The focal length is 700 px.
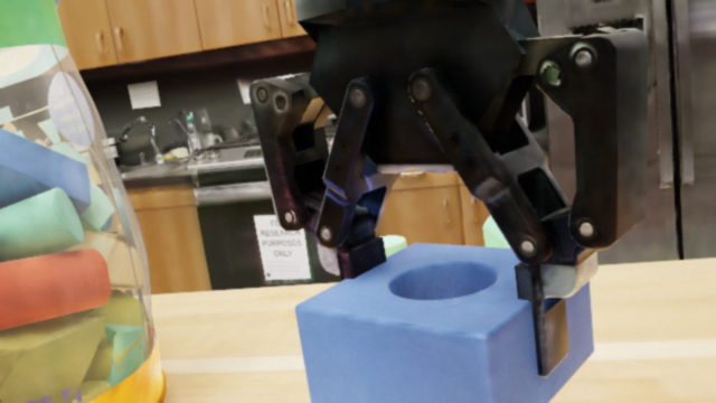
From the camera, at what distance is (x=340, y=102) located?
0.244 metres

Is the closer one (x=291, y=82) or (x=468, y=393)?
(x=468, y=393)

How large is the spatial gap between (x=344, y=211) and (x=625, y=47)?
11.0 centimetres

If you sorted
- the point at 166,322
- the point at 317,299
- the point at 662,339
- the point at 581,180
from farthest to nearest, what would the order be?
the point at 166,322 → the point at 662,339 → the point at 317,299 → the point at 581,180

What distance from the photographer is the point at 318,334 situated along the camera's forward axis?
0.237 meters

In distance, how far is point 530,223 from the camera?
20.4 centimetres

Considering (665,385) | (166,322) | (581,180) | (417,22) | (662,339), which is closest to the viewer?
(581,180)

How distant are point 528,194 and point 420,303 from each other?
1.97 inches

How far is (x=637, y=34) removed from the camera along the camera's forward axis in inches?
7.56

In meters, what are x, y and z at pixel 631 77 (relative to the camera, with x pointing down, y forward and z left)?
(-0.033, 0.188, -0.074)

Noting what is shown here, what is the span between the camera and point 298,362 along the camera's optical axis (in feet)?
1.728

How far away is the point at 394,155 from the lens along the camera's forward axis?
23.4cm

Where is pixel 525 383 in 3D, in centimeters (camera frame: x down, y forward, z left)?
(5.5, 21.2, -5.1)

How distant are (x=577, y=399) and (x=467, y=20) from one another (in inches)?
11.14

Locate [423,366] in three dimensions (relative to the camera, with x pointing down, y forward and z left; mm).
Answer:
(50, 210, -20)

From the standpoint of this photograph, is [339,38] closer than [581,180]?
No

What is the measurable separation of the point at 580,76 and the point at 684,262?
0.494 m

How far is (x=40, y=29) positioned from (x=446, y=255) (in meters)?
0.307

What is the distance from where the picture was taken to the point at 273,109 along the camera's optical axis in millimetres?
260

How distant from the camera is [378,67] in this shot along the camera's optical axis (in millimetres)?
228

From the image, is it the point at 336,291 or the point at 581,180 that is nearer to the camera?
the point at 581,180

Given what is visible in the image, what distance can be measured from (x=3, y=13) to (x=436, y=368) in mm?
340

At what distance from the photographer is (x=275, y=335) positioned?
0.590 metres
